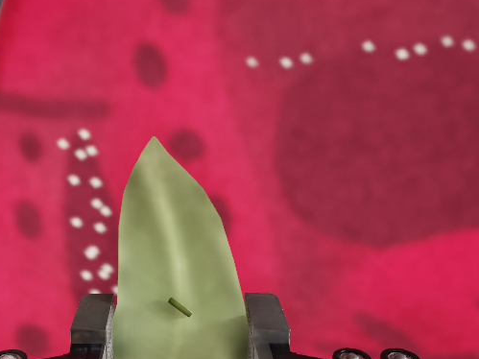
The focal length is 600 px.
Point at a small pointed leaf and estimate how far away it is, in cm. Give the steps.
Position in the image: (163, 288)
Edges: (118, 249), (230, 249)
Size in pixels = 230 - 118 = 112 px
Actual size ≈ 2.6 cm
Distance = focal length · actual size / size in pixels = 600 · 2.6 / 112 = 13.9 cm
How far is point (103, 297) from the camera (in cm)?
14.2
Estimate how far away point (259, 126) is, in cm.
17.4
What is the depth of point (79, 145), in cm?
18.1
